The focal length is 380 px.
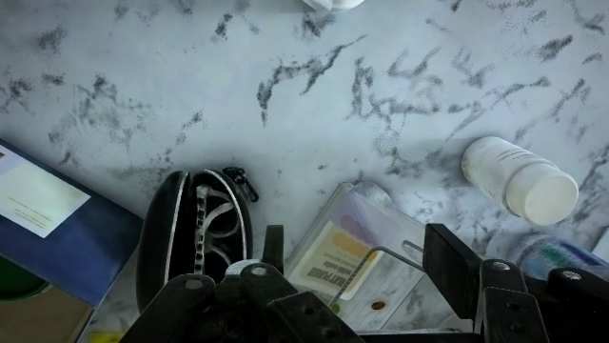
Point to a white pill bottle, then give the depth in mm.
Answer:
(485, 163), 343 mm

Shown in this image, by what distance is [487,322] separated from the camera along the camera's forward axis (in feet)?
0.282

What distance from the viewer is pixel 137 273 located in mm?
312

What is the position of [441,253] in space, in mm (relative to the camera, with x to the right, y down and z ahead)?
(53, 32, 146)

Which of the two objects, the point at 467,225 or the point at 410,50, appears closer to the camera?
the point at 410,50

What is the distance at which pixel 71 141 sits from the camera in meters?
0.345

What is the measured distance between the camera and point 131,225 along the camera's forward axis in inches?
14.03

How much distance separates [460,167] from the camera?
0.386 m

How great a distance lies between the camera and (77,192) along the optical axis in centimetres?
34.3

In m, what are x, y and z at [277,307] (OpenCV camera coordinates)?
(-0.006, 0.032, 0.089)

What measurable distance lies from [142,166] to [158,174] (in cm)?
1.7

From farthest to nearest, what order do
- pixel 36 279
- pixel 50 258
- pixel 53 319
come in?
pixel 53 319
pixel 36 279
pixel 50 258

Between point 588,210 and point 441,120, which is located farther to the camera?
point 588,210

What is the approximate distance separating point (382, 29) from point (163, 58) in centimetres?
19.3

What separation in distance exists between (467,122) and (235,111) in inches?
8.85

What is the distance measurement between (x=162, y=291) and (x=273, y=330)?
0.034 m

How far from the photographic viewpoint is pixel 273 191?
14.91 inches

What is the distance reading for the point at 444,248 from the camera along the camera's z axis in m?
0.142
